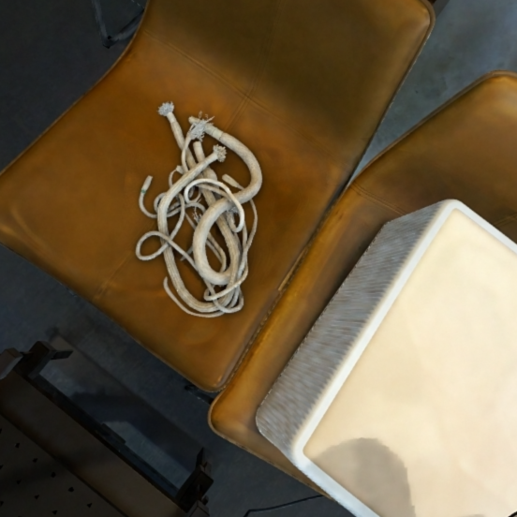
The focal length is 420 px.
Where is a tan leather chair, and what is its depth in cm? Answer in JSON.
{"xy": [323, 36], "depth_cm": 54.0}
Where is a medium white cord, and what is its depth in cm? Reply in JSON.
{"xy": [189, 136], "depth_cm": 67.9}
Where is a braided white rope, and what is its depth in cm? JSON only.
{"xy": [174, 189], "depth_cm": 64.2}
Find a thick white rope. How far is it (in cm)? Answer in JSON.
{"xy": [202, 233], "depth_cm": 60.9}
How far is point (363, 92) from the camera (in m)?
0.560
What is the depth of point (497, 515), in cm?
44.2
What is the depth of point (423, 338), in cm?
47.2
